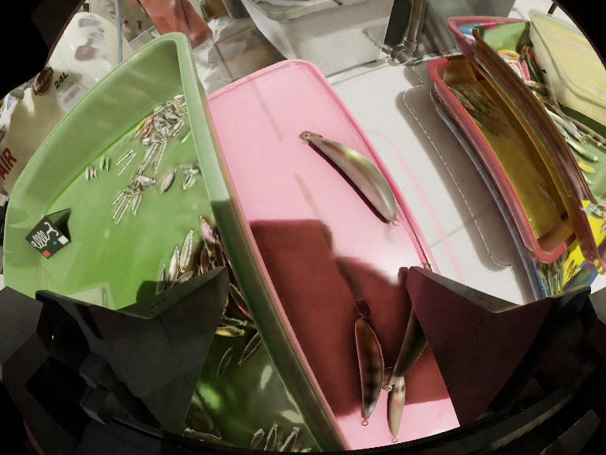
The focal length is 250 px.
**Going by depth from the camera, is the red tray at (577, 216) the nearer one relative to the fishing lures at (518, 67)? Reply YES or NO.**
YES.

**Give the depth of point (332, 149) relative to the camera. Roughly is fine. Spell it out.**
Five inches.

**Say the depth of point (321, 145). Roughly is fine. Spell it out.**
Five inches.

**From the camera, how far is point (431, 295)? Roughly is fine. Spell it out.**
Three inches.

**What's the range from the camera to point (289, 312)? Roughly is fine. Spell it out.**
Five inches.

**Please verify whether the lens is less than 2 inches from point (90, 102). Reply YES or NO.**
NO.

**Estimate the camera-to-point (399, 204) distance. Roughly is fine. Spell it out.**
Five inches.

